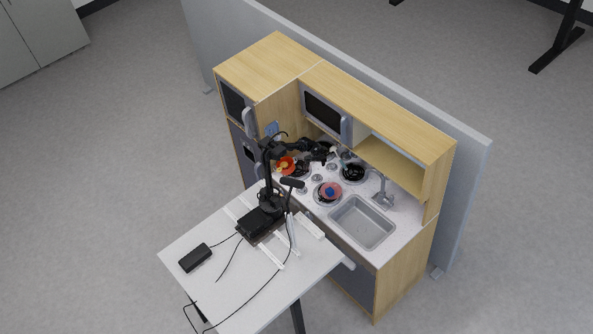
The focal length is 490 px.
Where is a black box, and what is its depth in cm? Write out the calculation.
Pixel: (199, 253)
Edge pixels: (181, 268), (208, 247)
Size in the image = √((208 - 181)² + (268 - 247)²) = 34 px
Real size ≈ 13.1 cm
Distance from the camera = focal length × real size / size in the image = 490 × 13.1 / 34 = 188.8 cm
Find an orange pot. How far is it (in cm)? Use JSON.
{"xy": [292, 167], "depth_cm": 225.9}
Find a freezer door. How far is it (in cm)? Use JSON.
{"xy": [245, 118], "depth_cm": 206.9}
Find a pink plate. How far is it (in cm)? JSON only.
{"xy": [337, 195], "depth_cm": 218.4}
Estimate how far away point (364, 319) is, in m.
2.458
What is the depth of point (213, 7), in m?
2.838
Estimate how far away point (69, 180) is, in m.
3.207
